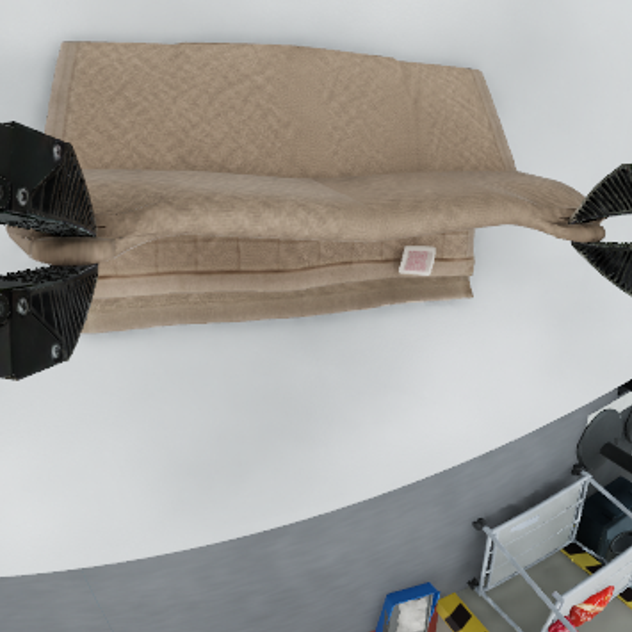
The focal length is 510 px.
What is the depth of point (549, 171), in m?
0.452
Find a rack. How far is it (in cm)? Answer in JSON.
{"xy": [581, 588], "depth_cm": 126.2}
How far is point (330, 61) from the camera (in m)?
0.349
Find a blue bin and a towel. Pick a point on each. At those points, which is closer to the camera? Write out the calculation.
Blue bin: at (390, 606), depth ≈ 154.5 cm
Towel: at (417, 155), depth ≈ 35.4 cm
Compare the depths: 35.4 < 154.5
Answer: towel
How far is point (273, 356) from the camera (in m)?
0.395
